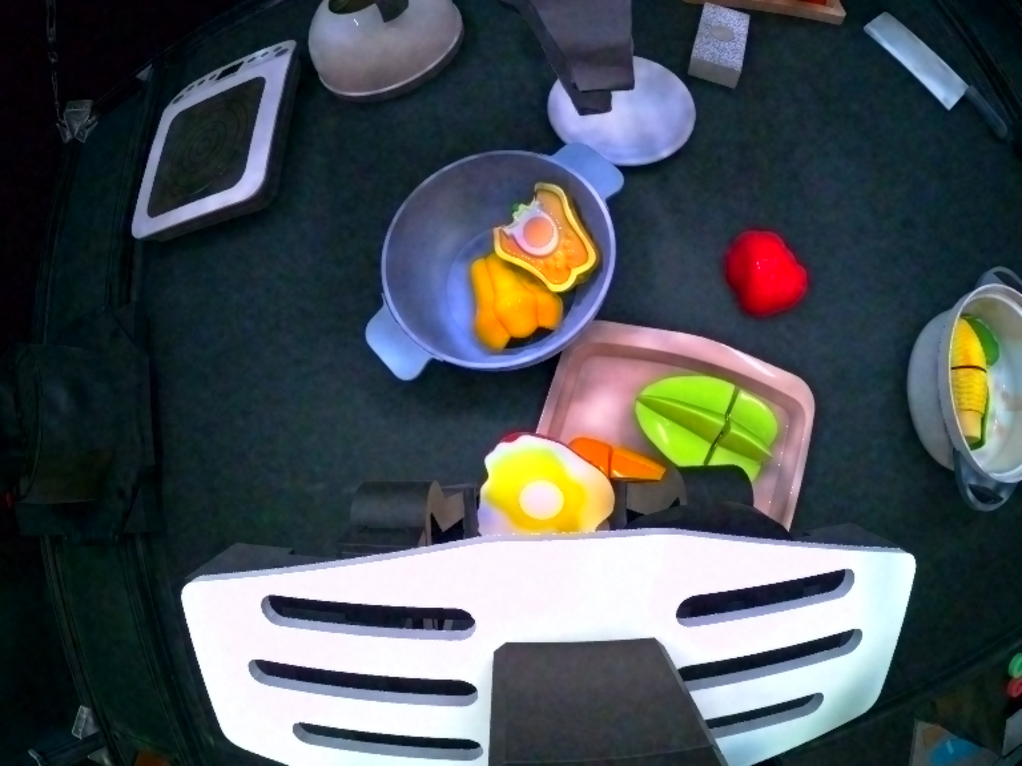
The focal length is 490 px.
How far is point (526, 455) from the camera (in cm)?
17.1
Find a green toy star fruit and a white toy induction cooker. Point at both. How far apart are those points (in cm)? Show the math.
Green toy star fruit: pixel (704, 400), depth ≈ 23.3 cm
White toy induction cooker: pixel (248, 129), depth ≈ 30.6 cm
Offset in the image plane ≈ 36.2 cm
Depth offset = 30.6 - 23.3 = 7.3 cm
Total distance = sqrt(offset in the image plane^2 + depth offset^2) = sqrt(36.2^2 + 7.3^2) = 36.9 cm
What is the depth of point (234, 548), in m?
0.095
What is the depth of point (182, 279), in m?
0.339
